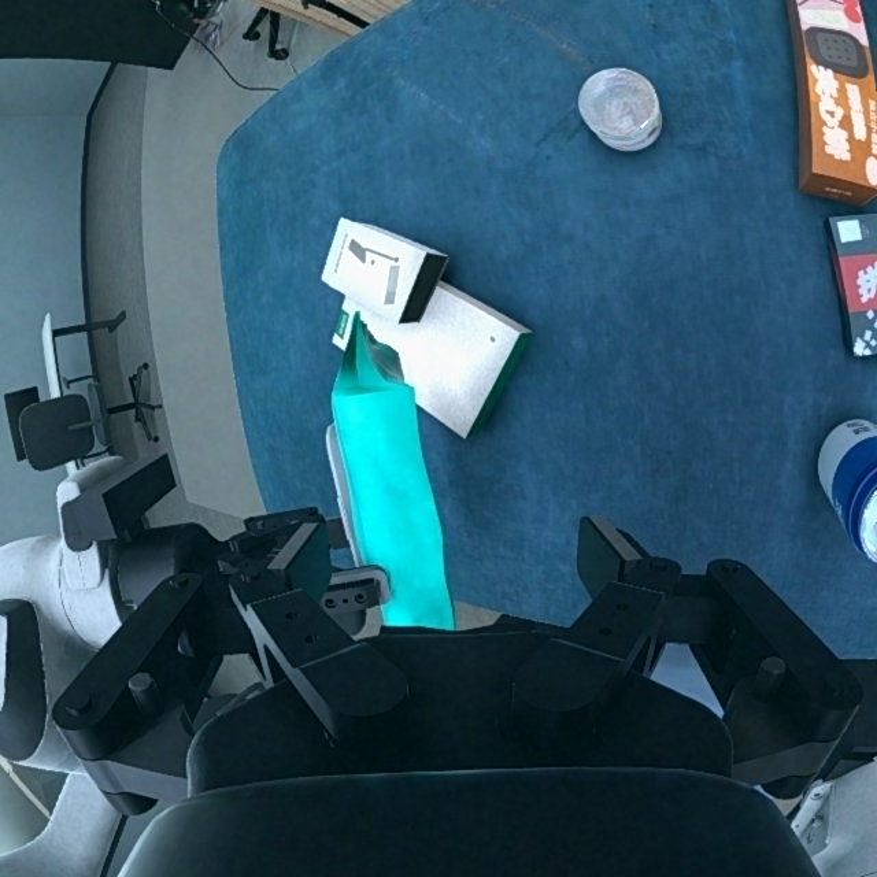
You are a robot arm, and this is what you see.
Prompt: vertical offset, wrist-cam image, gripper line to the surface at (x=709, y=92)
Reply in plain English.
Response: Target offset 279 mm up.

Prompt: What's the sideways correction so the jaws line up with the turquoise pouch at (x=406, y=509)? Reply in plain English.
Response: Estimate: 22 mm to the left.

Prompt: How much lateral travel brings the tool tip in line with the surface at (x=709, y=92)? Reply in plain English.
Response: 195 mm to the right, roughly.

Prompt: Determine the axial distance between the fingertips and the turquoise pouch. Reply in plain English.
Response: Looks like 60 mm.

